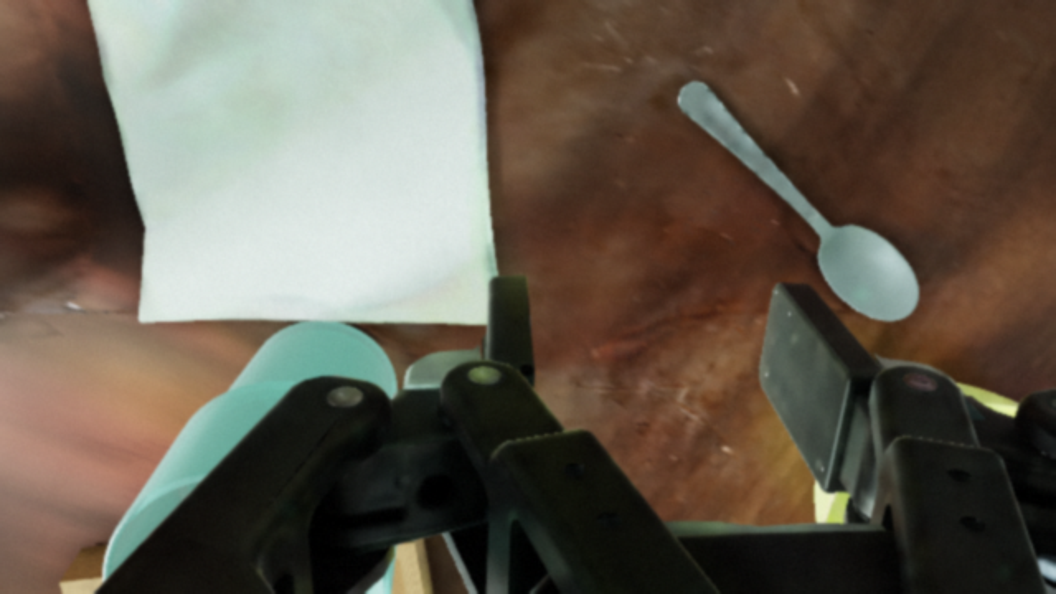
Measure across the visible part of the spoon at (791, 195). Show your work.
Physical size ≈ 13.5 cm
Edge pixels: (683, 87), (909, 313)
Size in pixels = √((909 - 683)² + (313 - 87)²) = 320 px
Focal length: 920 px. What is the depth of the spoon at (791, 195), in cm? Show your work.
Depth = focal length · physical size / size in pixels = 920 · 13.5 / 320 = 38.8 cm
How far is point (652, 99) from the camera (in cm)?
36.6
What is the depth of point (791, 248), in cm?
39.2
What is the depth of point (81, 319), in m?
0.390
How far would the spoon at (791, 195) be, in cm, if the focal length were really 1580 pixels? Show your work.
Depth = focal length · physical size / size in pixels = 1580 · 13.5 / 320 = 66.7 cm
